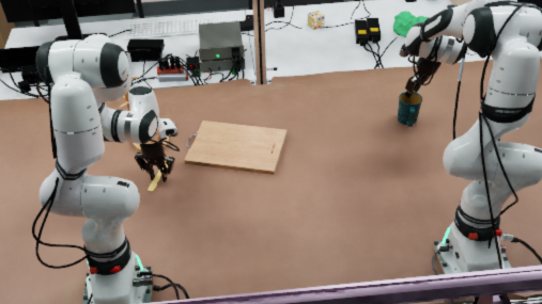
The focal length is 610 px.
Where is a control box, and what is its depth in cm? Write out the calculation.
Pixel: (217, 44)
Edge pixels: (198, 53), (243, 49)
Span in pixels = √((243 - 198)² + (53 - 49)²) = 45 px
Real span ≈ 18.4 cm
Depth = focal length · real span / span in pixels = 610 · 18.4 / 45 = 249.4 cm
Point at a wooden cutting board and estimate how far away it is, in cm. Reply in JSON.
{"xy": [239, 155], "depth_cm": 215.7}
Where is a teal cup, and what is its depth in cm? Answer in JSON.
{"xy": [409, 110], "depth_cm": 220.8}
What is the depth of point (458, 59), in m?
1.856
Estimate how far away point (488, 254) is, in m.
1.697
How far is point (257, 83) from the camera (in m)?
2.466
